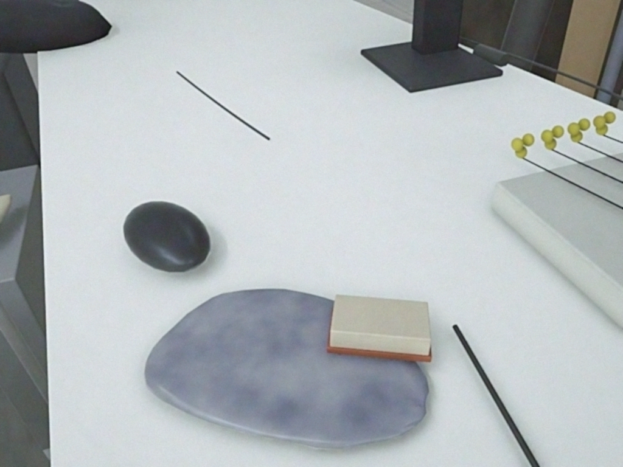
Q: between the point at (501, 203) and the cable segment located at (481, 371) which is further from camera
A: the point at (501, 203)
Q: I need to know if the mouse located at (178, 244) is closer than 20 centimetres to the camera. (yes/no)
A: no
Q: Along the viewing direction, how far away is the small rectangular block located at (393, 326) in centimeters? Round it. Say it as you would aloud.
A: thirty-two centimetres
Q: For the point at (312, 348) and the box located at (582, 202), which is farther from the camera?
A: the box located at (582, 202)
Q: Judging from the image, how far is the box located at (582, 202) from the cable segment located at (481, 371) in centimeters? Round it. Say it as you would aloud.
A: eighteen centimetres
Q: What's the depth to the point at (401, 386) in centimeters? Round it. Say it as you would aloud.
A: thirty centimetres
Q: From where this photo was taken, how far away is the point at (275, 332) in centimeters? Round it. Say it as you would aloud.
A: thirty-four centimetres
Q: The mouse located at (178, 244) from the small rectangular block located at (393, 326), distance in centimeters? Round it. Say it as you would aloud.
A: eighteen centimetres
